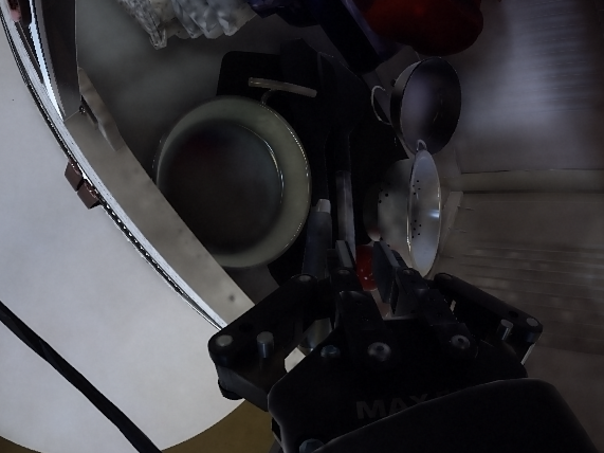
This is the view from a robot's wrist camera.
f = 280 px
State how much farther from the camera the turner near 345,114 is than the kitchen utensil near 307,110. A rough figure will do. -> 1 inch
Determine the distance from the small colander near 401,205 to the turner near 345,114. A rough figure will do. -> 3 inches
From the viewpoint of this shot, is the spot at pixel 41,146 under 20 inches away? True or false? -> True
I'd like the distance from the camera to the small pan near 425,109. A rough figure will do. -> 9 inches
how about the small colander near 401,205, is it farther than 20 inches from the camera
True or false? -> False
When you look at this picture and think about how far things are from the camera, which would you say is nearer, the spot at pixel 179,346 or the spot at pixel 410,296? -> The spot at pixel 410,296
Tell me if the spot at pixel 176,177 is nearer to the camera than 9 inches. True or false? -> True
